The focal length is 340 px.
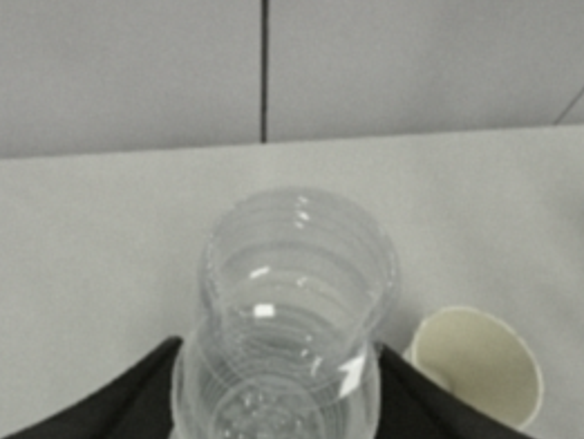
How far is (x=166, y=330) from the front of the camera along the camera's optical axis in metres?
0.272

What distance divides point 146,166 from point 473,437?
0.415m

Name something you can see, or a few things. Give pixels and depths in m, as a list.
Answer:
- clear water bottle (307, 312): 0.112 m

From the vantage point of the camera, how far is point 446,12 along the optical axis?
405 mm

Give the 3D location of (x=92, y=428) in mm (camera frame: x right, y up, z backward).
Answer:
(-38, -40, -53)

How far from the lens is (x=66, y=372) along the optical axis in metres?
0.239

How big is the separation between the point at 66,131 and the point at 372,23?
1.158 ft

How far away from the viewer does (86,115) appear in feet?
1.308

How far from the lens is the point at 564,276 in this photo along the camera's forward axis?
35.1 cm

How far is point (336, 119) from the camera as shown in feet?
1.538

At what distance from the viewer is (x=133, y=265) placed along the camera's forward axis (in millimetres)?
314

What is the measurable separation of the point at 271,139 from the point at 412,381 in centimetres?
41.6

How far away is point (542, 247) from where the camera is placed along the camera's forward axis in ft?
1.229

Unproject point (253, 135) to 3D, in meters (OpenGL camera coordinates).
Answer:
(-0.054, 0.091, -0.461)
